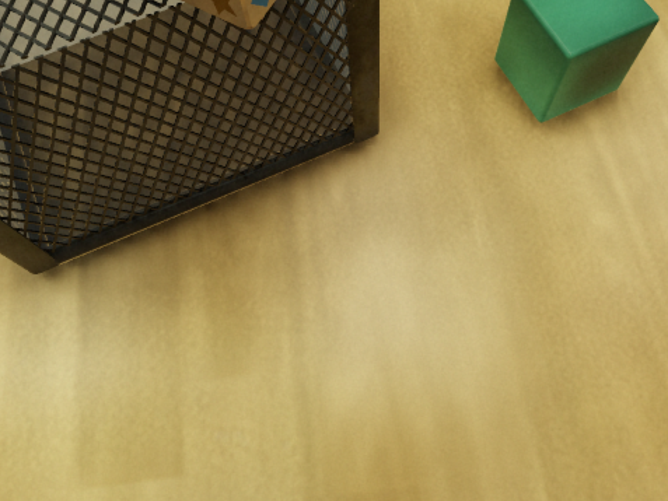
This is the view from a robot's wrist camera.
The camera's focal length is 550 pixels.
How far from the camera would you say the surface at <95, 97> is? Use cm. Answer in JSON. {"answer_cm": 11}
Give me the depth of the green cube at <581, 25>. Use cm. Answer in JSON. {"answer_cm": 14}
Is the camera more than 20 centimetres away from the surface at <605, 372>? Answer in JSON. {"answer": false}
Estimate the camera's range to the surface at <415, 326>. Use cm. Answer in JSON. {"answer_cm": 14}
